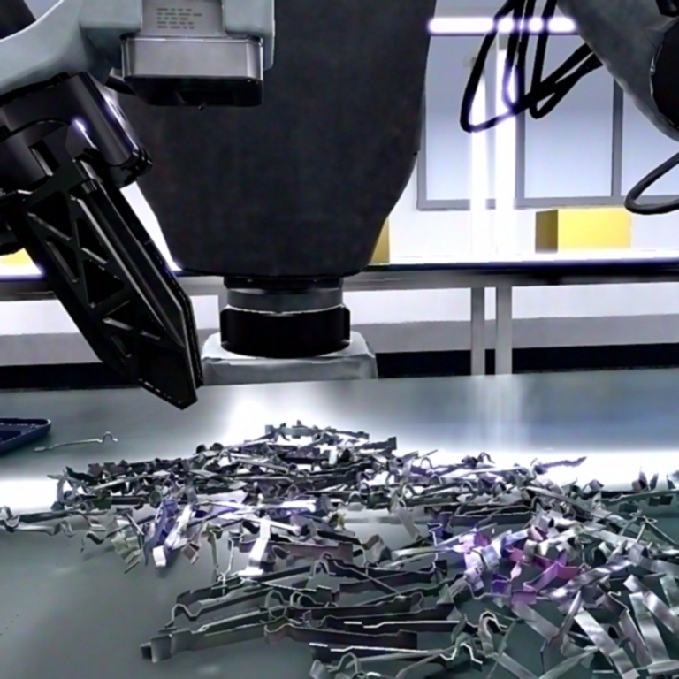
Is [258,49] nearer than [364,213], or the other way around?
[258,49]

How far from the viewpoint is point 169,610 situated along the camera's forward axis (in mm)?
168

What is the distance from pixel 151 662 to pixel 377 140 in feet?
1.17

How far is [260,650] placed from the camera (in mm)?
151

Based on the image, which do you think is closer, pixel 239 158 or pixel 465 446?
pixel 465 446

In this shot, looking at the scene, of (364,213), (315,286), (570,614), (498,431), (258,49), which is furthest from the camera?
(315,286)

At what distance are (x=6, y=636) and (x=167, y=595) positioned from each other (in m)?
0.04

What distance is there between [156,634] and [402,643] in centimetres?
5.3

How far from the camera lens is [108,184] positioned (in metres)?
0.26

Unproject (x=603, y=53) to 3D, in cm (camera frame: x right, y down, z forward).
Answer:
(14.4, -15.6, 40.3)

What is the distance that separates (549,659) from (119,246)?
16.0 centimetres

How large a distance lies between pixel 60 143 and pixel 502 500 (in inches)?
6.68

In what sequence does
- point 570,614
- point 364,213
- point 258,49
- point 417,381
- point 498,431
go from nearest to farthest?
point 570,614 → point 258,49 → point 498,431 → point 417,381 → point 364,213

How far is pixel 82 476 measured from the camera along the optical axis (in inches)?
10.05

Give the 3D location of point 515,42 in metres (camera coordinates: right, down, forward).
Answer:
(0.107, -0.179, 0.448)

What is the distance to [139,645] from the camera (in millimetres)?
153

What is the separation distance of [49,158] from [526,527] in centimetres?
19.7

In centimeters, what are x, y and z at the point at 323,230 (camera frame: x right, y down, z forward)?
(-1.0, -6.9, 46.8)

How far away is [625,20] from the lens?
38.6 cm

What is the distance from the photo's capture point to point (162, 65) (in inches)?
8.59

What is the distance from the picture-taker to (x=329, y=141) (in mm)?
441

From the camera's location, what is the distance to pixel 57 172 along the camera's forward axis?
21.1 cm

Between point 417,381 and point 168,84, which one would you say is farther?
point 417,381
